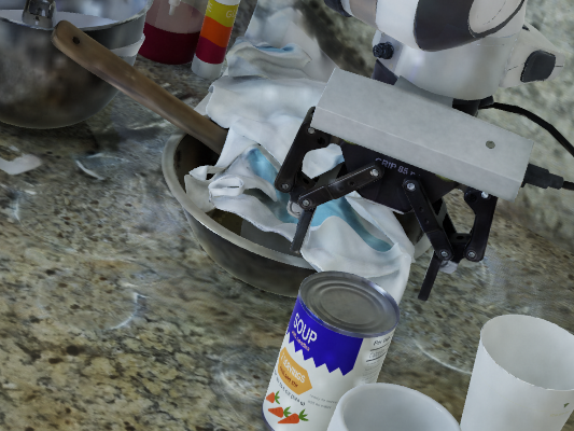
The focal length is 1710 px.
What is the distance between the camera and the white cup at (541, 372)? Answer: 1.28 m
When you look at this photo, can you tell me which of the two, the spot at pixel (463, 347) or the spot at pixel (385, 82), is positioned farther away from the camera that took it? Answer: The spot at pixel (463, 347)
What distance separates the wooden spatula at (195, 126) from the camera? Answer: 1.44 m
how much deeper in the frame is the spot at pixel (264, 58) than the spot at pixel (489, 41) Answer: 0.49 m
What depth does the camera see the spot at pixel (21, 164) at? Answer: 1.47 m
As seen in the photo, which lies farther from the camera: the spot at pixel (382, 144) or the spot at pixel (209, 258)? Answer: The spot at pixel (209, 258)
What's the straight distance from the wooden spatula at (195, 126) over to the white cup at (541, 372)? Answer: 0.37 m
